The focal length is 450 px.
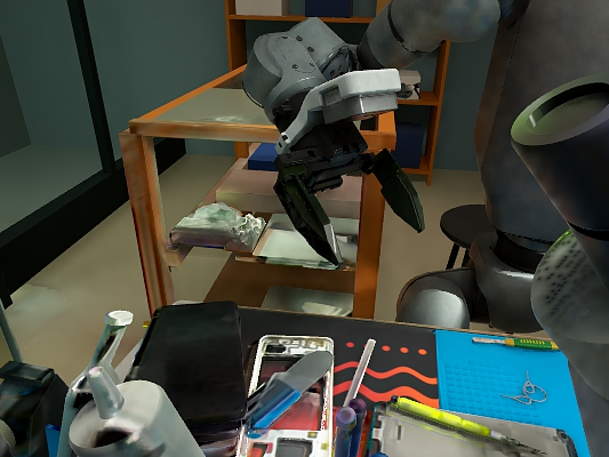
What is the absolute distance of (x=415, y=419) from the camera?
0.379m

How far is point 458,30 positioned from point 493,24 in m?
0.029

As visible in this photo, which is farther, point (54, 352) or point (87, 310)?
point (87, 310)

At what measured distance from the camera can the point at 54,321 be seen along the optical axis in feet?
5.353

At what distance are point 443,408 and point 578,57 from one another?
1.059ft

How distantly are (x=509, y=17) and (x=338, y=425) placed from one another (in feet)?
1.276

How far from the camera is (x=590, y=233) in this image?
0.390 ft

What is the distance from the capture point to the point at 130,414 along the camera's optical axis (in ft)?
0.688

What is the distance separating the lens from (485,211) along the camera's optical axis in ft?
4.521

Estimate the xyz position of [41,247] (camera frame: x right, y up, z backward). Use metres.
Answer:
(-1.089, -0.078, -1.916)

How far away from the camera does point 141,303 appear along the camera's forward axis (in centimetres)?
172.5

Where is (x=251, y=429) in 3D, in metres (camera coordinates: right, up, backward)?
(-0.044, -0.169, -0.383)

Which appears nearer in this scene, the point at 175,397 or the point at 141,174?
the point at 175,397

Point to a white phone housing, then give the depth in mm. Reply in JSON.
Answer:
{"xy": [251, 435], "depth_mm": 377}

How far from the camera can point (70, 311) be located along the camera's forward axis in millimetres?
1683

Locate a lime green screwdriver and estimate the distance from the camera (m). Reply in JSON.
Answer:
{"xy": [422, 408], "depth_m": 0.374}

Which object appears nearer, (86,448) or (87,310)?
(86,448)

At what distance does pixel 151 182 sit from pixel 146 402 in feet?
2.114

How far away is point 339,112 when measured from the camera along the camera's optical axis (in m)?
0.317
